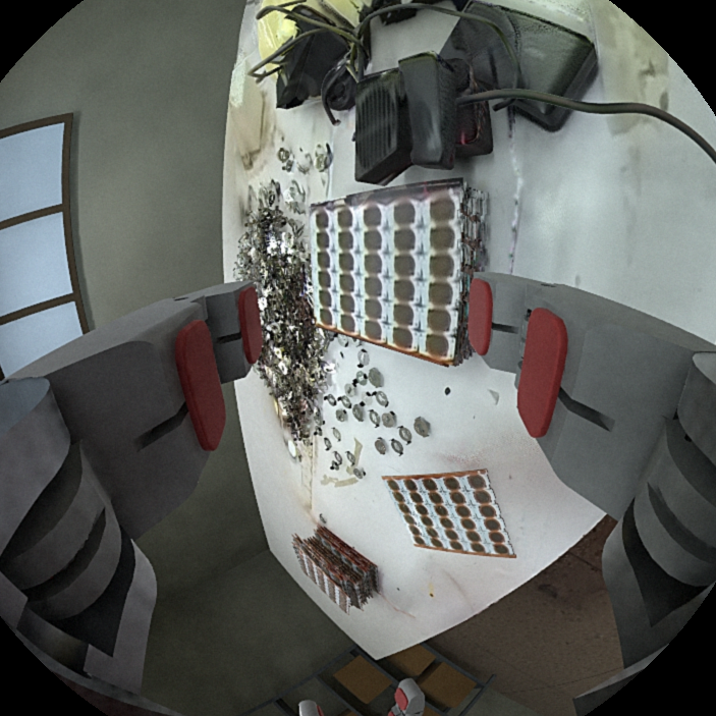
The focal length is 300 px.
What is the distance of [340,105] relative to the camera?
0.712 feet

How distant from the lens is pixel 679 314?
0.344 feet

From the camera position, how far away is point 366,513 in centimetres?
41.8

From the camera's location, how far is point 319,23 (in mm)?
123

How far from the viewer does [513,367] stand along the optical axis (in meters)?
0.106

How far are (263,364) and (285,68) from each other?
15.92 inches

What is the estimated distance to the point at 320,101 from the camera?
0.813 feet

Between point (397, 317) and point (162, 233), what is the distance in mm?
1389

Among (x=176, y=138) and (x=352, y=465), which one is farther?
(x=176, y=138)

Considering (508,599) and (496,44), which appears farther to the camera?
(508,599)

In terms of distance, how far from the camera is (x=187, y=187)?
1.085 metres

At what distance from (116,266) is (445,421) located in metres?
1.451

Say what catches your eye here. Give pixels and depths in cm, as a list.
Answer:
- power cable (484,96): 11.6 cm
- empty circuit board (365,295): 23.8 cm
- black adapter box (388,144): 15.3 cm

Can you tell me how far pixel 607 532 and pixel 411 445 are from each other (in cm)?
117.4

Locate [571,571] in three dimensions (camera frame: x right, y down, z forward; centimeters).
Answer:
(97.2, 96.7, 87.3)

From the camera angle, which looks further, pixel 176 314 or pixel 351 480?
pixel 351 480

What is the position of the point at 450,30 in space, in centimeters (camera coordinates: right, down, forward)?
(7.9, -26.1, 12.8)

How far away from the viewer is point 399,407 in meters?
0.305
